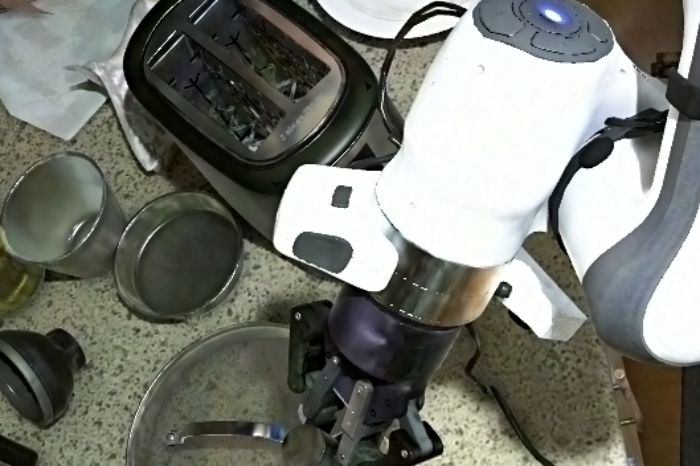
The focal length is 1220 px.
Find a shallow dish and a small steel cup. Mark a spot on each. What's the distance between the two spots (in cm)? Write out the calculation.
Shallow dish: pixel (181, 268), depth ≈ 117.4 cm
Small steel cup: pixel (77, 221), depth ≈ 121.3 cm
Gap in the image plane ≈ 12.4 cm
Depth gap = 121.3 - 117.4 = 3.9 cm
Distance = √(gap in the image plane² + depth gap²) = √(12.4² + 3.9²) = 13.0 cm
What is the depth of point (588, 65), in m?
0.590
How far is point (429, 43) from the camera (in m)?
1.195
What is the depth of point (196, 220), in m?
1.188
